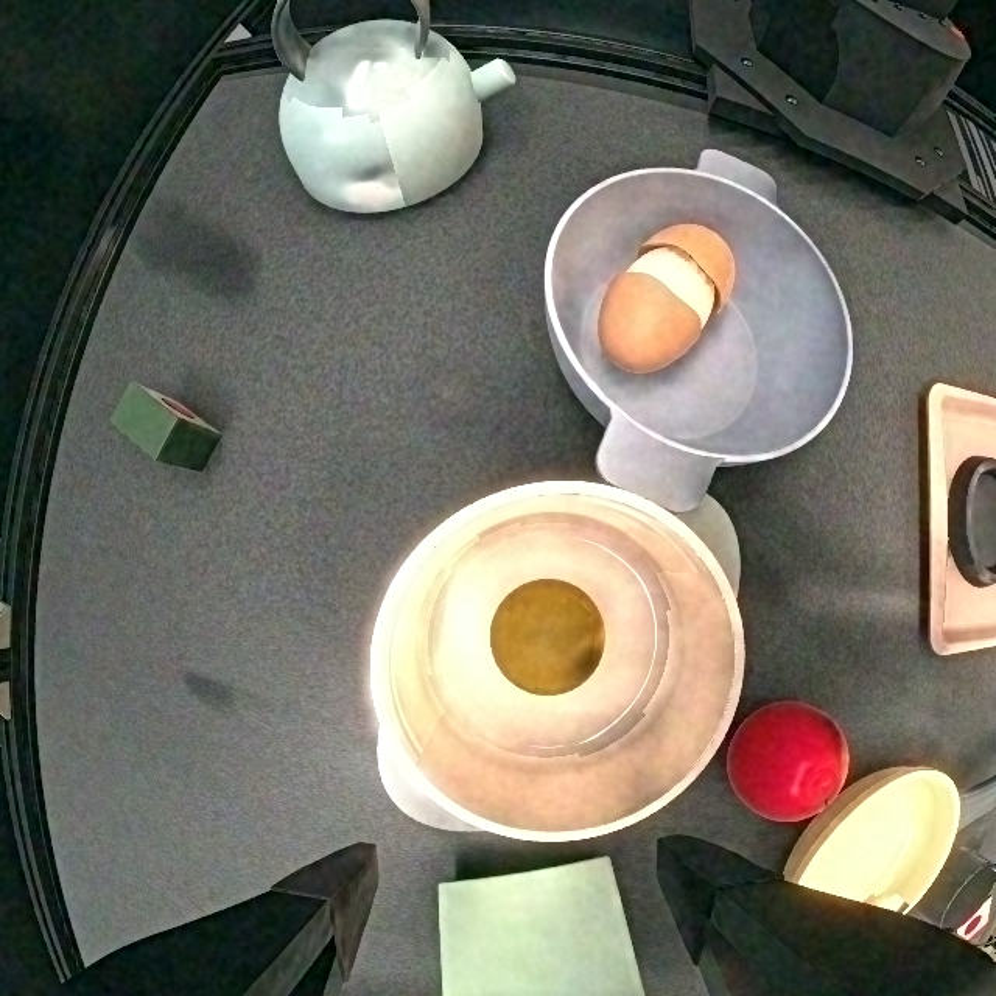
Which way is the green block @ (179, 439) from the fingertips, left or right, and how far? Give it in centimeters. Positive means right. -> -13.6
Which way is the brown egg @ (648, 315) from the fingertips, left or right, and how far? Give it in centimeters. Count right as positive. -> +4.9
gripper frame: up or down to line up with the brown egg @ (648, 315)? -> up
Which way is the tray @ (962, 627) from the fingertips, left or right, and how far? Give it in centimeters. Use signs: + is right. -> +24.9
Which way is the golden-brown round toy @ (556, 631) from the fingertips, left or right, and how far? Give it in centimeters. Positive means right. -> +1.4
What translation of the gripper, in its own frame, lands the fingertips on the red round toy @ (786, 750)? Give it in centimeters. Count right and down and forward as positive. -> [+10.2, +2.2, +5.4]
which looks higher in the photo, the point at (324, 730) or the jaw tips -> the point at (324, 730)
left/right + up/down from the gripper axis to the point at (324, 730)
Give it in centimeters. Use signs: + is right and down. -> [-8.0, +3.7]
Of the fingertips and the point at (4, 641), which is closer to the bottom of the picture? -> the fingertips
